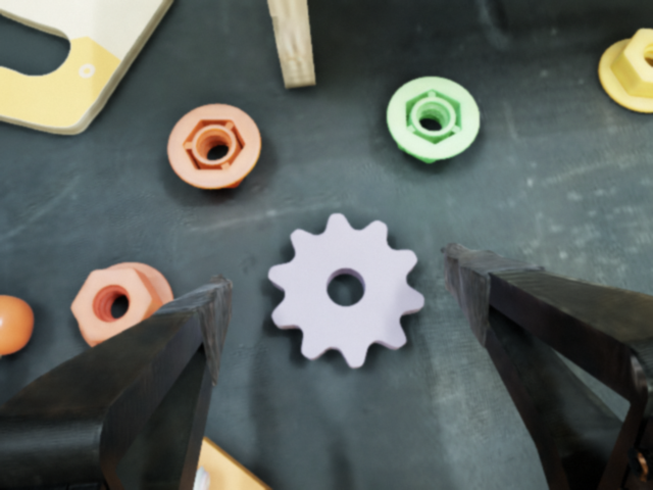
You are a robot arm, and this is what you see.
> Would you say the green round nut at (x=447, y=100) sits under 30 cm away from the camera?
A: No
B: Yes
B
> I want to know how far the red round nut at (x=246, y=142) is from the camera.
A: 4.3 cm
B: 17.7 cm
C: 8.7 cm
B
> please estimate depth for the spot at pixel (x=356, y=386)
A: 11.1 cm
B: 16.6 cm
B
